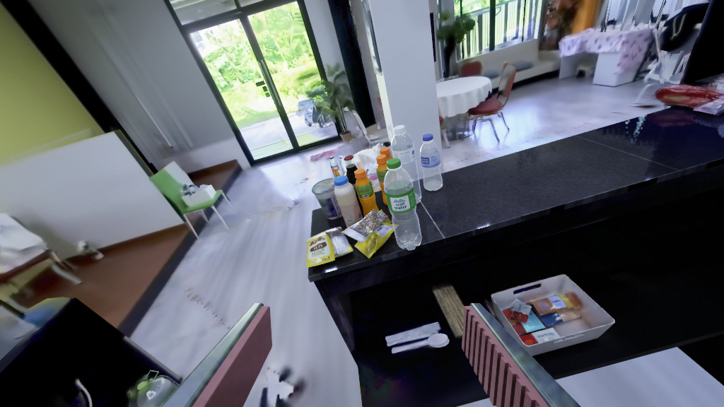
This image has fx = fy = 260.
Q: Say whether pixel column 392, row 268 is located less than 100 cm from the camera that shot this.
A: Yep.
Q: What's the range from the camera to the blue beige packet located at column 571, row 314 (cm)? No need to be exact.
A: ~79 cm.
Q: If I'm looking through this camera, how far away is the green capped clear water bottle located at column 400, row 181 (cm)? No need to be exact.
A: ~53 cm.
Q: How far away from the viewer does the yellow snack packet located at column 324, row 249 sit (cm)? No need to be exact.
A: ~67 cm.
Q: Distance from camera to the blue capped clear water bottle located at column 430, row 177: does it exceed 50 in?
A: Nope.
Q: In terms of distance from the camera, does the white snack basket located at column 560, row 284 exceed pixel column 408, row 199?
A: Yep.
